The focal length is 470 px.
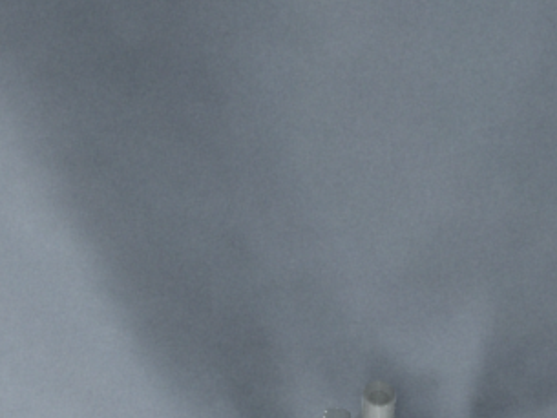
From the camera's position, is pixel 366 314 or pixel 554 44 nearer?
pixel 554 44

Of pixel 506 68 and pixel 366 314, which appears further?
pixel 366 314

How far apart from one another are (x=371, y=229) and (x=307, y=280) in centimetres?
1.3

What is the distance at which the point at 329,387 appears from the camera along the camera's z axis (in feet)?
0.270

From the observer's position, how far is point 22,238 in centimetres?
7.3

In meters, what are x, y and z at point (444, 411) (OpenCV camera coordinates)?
(0.031, 0.038, 0.083)

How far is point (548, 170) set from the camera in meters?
0.058

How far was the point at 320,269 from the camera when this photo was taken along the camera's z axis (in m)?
0.070

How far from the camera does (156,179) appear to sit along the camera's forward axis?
2.57 inches

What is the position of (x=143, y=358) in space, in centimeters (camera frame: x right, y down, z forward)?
(-2.3, 2.6, 8.3)

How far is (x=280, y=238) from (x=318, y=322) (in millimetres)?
17

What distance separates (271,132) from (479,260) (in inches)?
1.37

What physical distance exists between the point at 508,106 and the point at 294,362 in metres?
0.052

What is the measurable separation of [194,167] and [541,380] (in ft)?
0.223

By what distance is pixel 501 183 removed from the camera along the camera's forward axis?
6.0 cm

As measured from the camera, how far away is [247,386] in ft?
0.275

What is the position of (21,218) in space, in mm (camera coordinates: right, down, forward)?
(-35, 2, 71)

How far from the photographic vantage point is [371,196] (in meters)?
0.063

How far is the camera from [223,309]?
75mm
